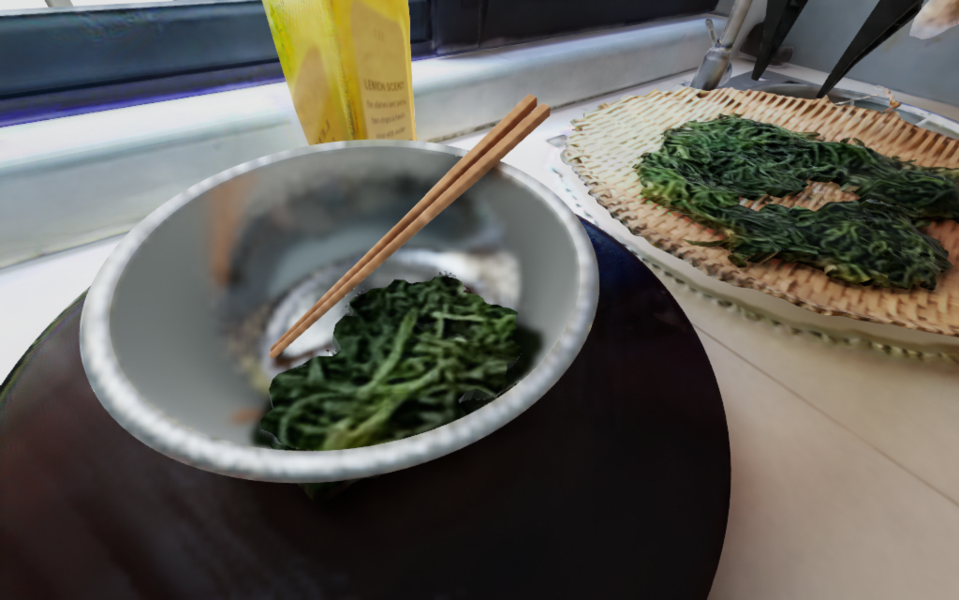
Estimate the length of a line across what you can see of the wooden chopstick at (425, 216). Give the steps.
Real size ≈ 22.2 cm
Edge pixels: (270, 357), (549, 106)
Size in the image = √((549 - 270)² + (357 - 106)²) = 375 px
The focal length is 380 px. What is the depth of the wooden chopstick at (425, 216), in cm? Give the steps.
Depth = focal length · real size / size in the image = 380 · 22.2 / 375 = 22.5 cm
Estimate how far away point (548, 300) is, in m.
0.204
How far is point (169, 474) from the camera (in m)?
0.163
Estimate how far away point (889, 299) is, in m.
0.320
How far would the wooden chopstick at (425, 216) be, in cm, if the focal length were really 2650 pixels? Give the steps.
Depth = focal length · real size / size in the image = 2650 · 22.2 / 375 = 156.9 cm
